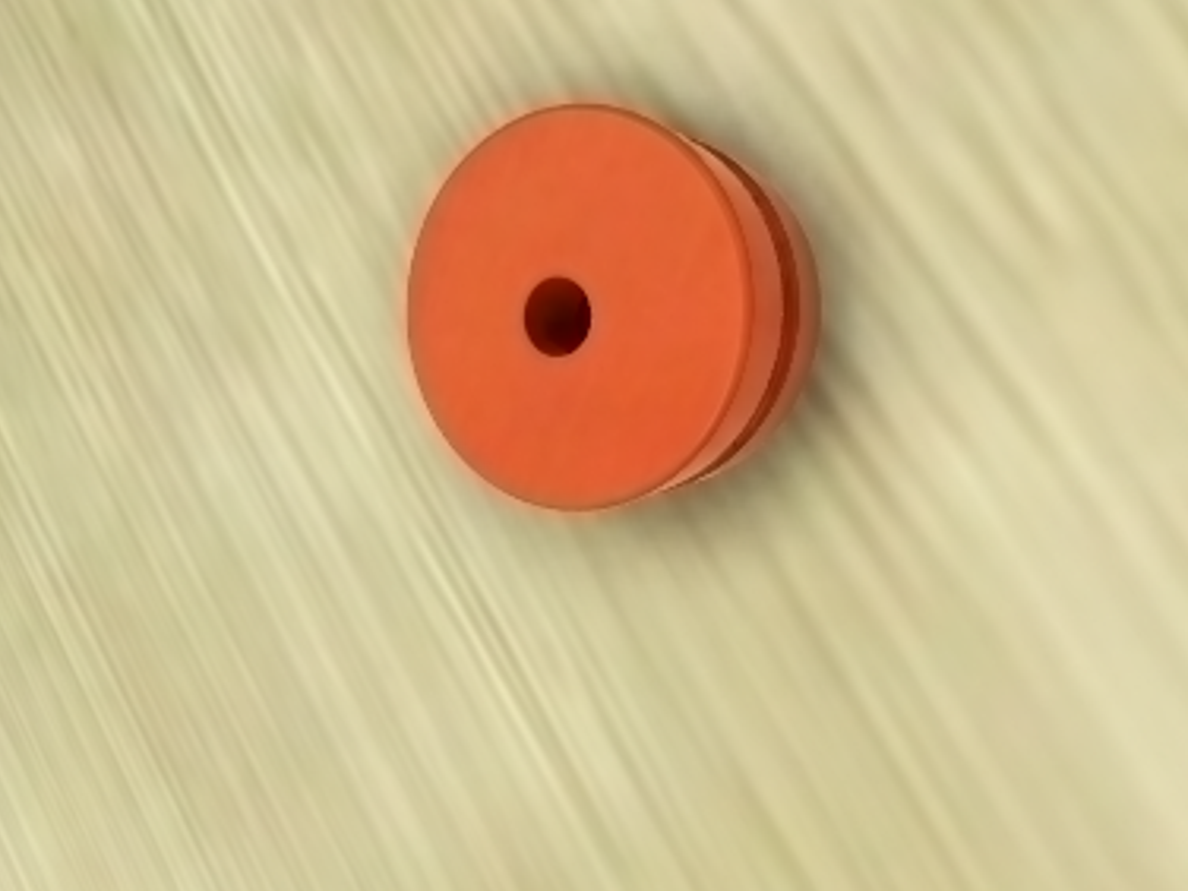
Question: What's the camera depth reading for the orange disc seen at x=605, y=222?
Answer: Depth: 72 mm.

Question: Can I get the width of the orange disc seen at x=605, y=222?
Answer: The orange disc seen at x=605, y=222: about 36 mm.

